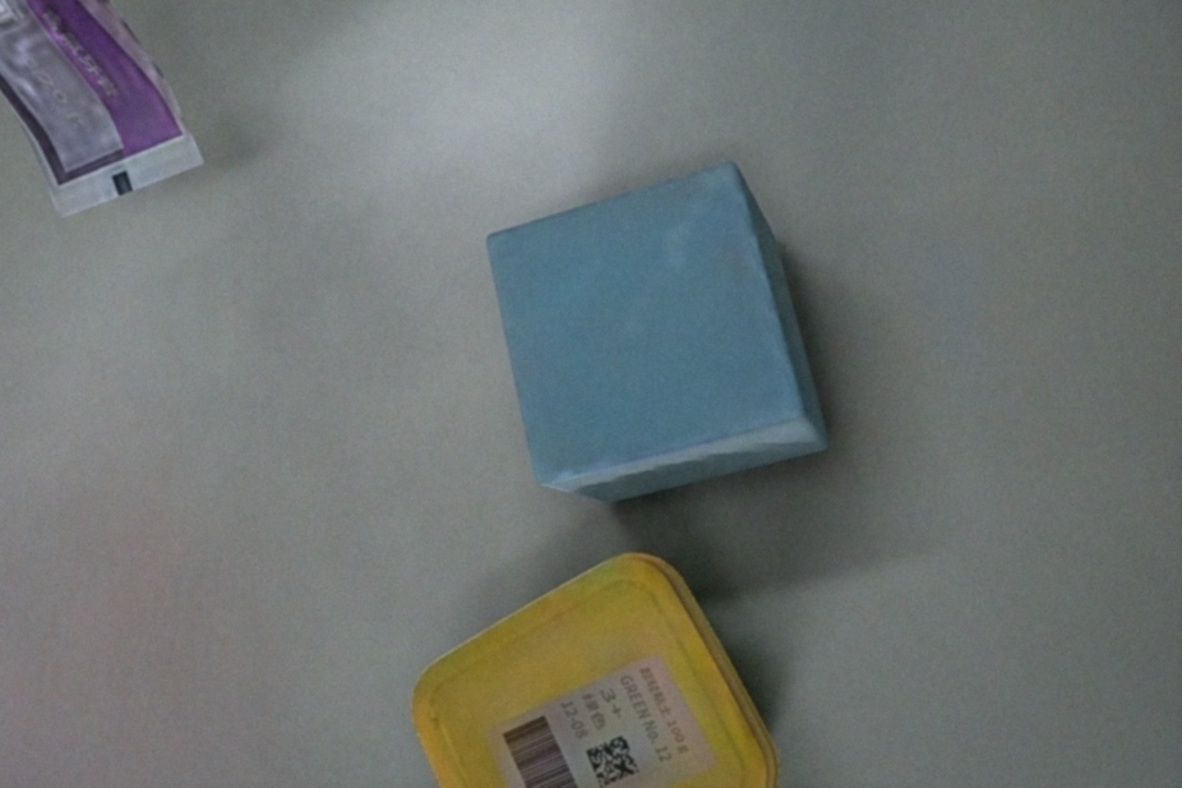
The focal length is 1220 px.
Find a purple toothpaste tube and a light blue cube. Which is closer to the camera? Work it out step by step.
Purple toothpaste tube: at (129, 143), depth ≈ 36.8 cm
Light blue cube: at (655, 345), depth ≈ 31.0 cm
Comparison: 31.0 < 36.8
Closer: light blue cube
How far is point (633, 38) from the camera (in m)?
0.402
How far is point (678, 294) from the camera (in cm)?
31.0
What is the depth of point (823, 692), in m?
0.348
